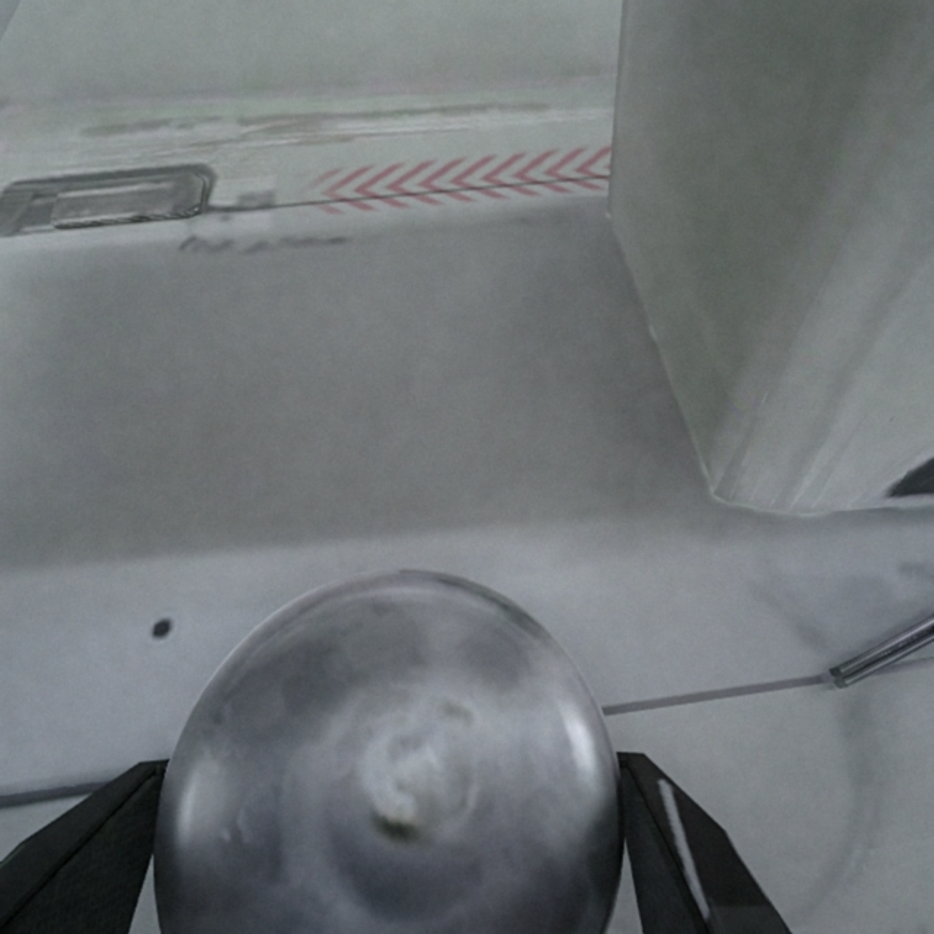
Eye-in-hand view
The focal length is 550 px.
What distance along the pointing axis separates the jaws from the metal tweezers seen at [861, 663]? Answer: approximately 3.2 cm
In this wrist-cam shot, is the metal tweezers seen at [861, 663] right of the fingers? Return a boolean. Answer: true
